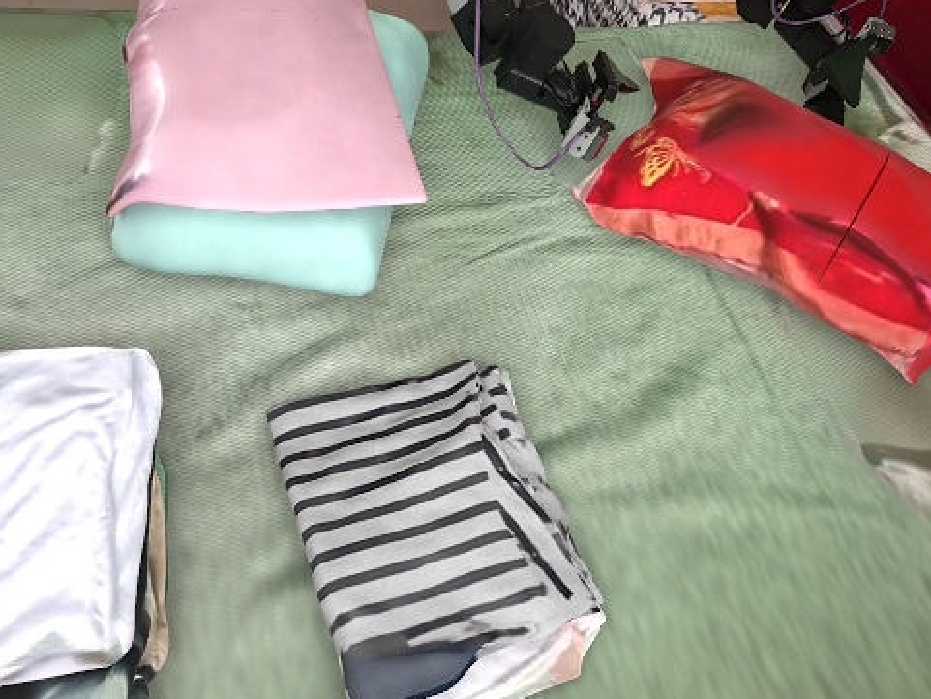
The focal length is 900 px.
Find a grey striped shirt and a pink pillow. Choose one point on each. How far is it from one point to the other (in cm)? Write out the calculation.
Grey striped shirt: pixel (415, 608), depth: about 84.0 cm
Pink pillow: pixel (204, 103), depth: about 99.2 cm
Difference across the image: about 58.0 cm
Depth difference = 99.2 - 84.0 = 15.2 cm
Total distance = sqrt(difference across the image^2 + depth difference^2) = sqrt(58.0^2 + 15.2^2) = 60.0 cm
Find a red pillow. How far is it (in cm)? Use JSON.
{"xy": [730, 182], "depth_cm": 123.5}
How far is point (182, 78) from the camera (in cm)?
100.9
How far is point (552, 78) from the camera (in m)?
1.173
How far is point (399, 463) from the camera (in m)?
0.931
